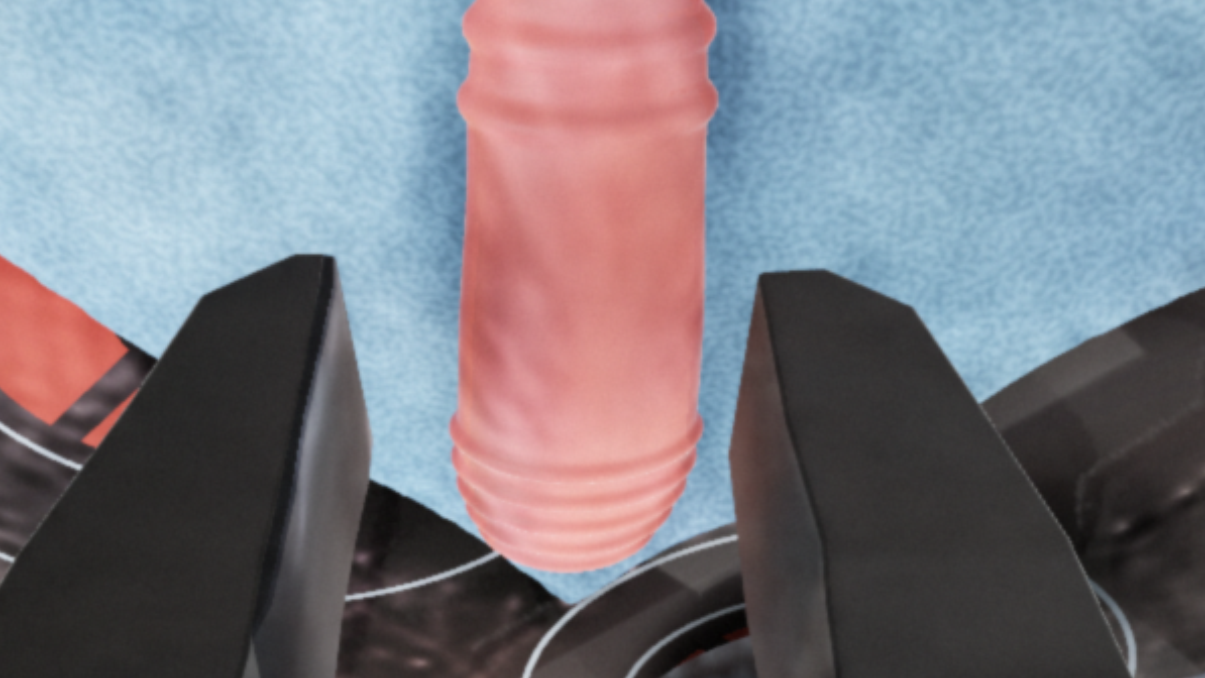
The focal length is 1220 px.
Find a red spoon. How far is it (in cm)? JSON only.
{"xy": [580, 227], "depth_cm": 9.4}
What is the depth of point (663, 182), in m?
0.093
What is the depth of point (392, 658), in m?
0.178
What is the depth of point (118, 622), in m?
0.066
